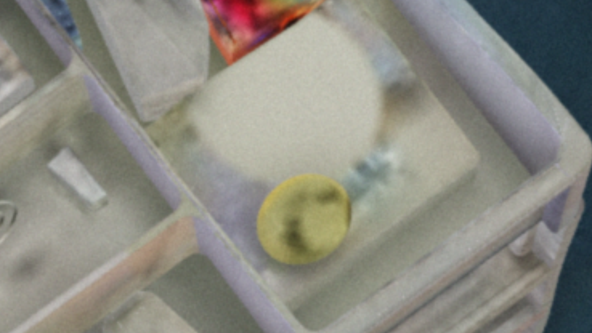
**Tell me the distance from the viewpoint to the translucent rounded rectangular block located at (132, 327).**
74.1 cm

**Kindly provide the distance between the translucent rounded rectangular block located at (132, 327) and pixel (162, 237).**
2.6 cm

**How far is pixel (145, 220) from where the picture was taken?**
76.9 cm

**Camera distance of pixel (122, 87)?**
77.8 cm

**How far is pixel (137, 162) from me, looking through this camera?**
77.3 cm

